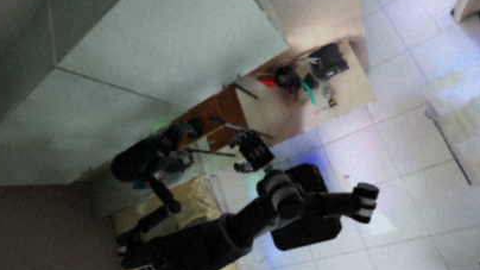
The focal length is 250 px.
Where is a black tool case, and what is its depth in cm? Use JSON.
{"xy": [330, 48], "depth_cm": 172.7}
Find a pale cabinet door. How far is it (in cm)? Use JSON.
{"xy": [145, 42], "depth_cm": 83.4}
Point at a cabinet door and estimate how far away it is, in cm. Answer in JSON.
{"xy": [18, 167], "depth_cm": 138.9}
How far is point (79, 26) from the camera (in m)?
0.769
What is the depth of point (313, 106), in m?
1.839
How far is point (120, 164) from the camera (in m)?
1.702
